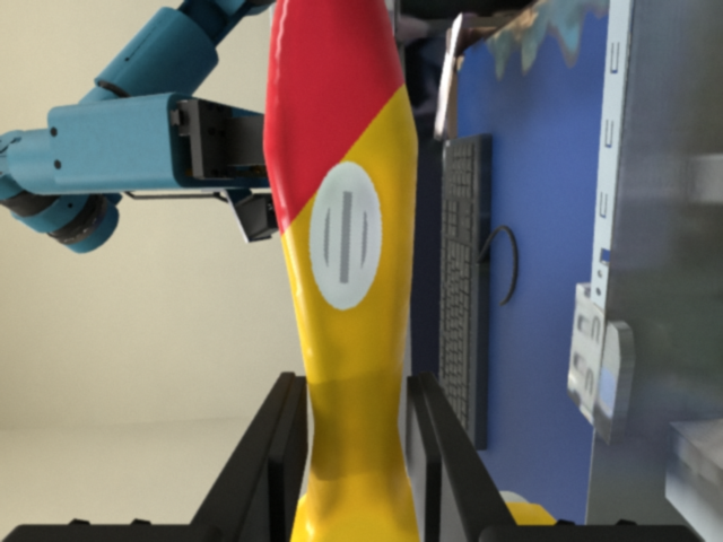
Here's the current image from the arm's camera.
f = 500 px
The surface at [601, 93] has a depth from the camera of 0.367 metres.
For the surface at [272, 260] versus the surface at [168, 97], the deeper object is the surface at [272, 260].
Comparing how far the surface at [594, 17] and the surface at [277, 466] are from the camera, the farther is the surface at [594, 17].
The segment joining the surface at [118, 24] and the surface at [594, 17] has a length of 1.182 metres.
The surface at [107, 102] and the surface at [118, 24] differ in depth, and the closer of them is the surface at [107, 102].
